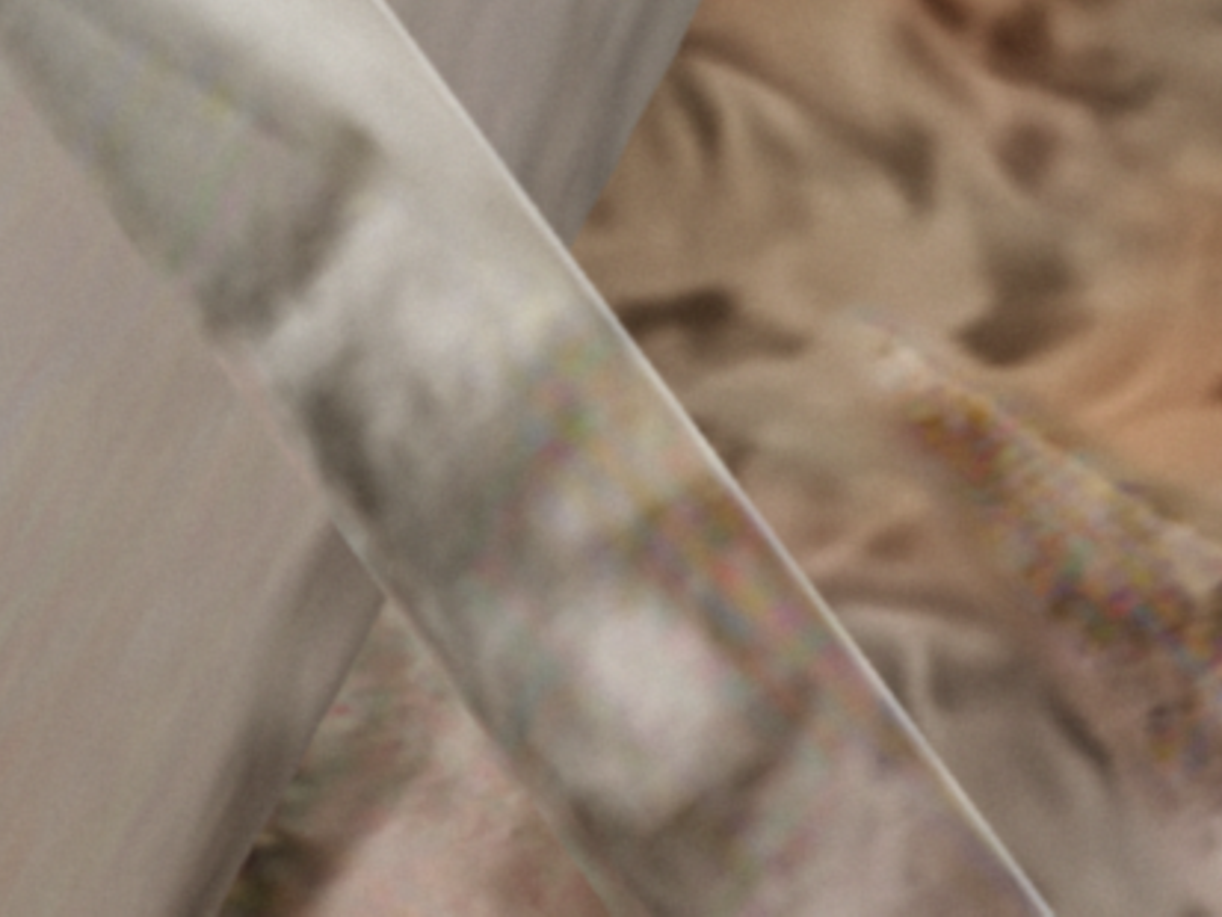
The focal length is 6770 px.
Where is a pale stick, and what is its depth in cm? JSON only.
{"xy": [303, 291], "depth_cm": 44.5}
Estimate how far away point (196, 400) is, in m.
0.617
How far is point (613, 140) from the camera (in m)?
0.759
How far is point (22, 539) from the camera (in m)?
0.574
